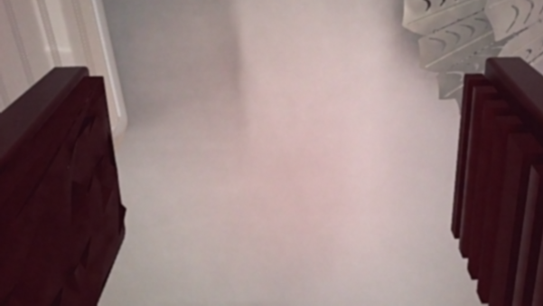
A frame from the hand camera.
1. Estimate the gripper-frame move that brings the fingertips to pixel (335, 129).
right by 0.016 metres, down by 0.054 metres, forward by 0.129 metres
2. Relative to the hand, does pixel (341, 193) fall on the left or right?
right
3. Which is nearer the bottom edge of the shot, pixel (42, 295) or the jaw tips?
pixel (42, 295)
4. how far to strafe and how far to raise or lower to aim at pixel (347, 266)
right by 0.023 metres, down by 0.116 metres
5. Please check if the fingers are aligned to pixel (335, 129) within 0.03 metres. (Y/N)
N
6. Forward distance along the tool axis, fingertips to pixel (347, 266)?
about 0.141 metres
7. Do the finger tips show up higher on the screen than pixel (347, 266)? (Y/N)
Y
